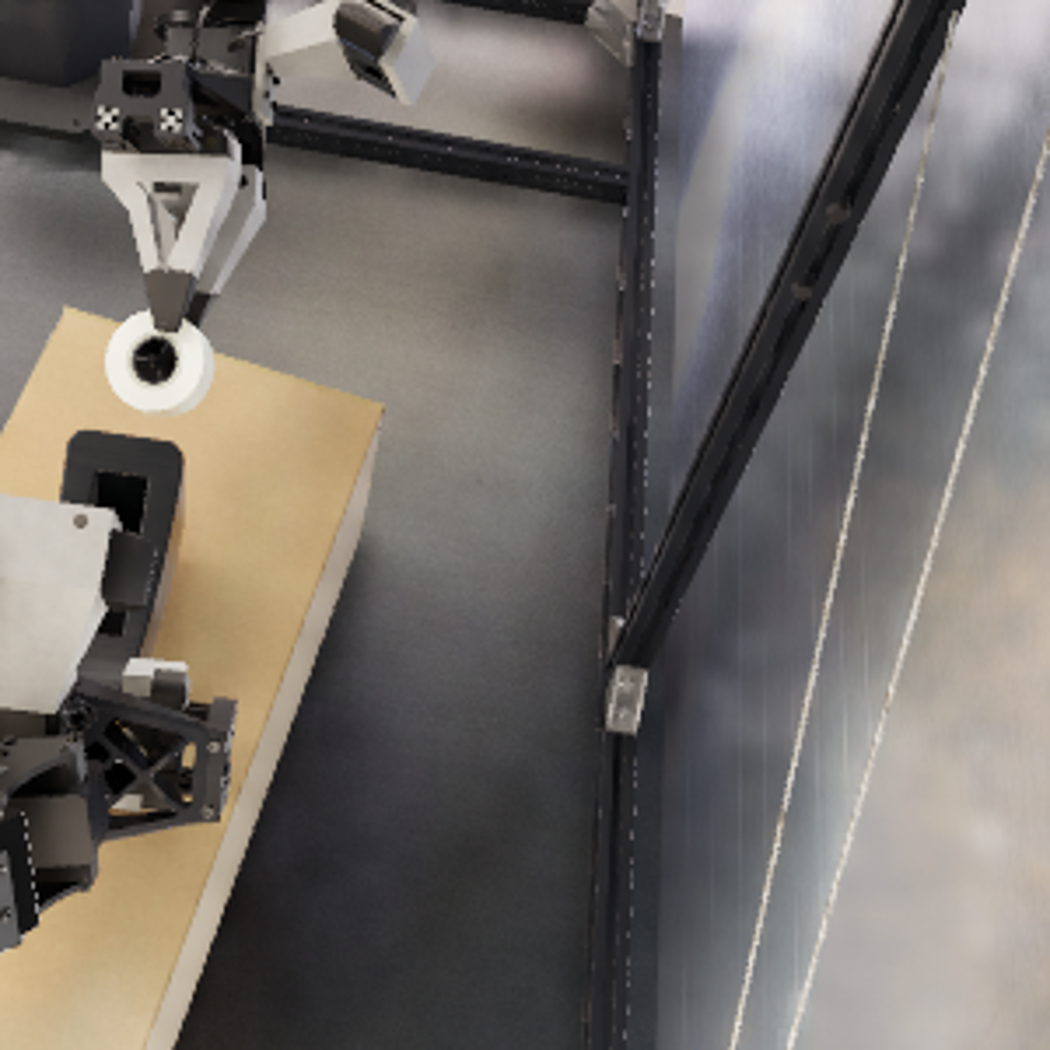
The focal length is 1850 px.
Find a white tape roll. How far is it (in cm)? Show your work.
Location: (138, 351)
Endpoints: (105, 354), (213, 376)
Apparent size = √((213 - 105)² + (376 - 354)²) = 110 px
Actual size ≈ 5.4 cm
Distance from the camera = focal length · actual size / apparent size = 1850 · 5.4 / 110 = 90.8 cm
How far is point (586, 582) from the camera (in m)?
1.138
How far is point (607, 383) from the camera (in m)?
1.221
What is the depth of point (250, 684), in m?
0.920
